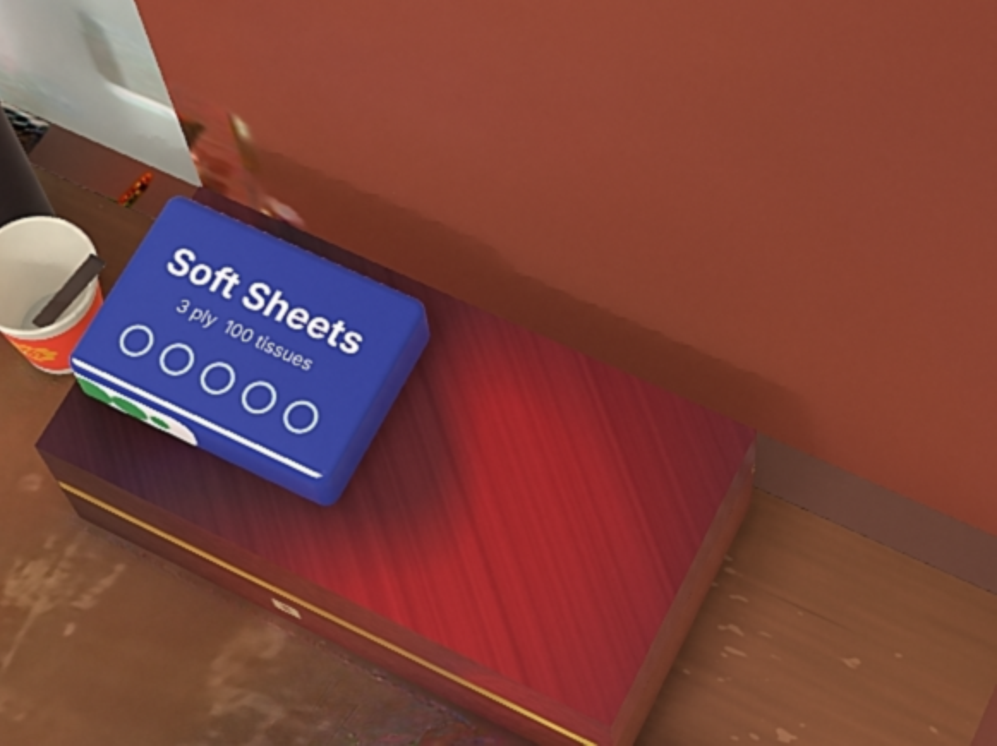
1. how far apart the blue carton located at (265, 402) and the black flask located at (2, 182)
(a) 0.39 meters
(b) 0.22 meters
(b)
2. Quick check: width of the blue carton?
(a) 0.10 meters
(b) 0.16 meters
(b)
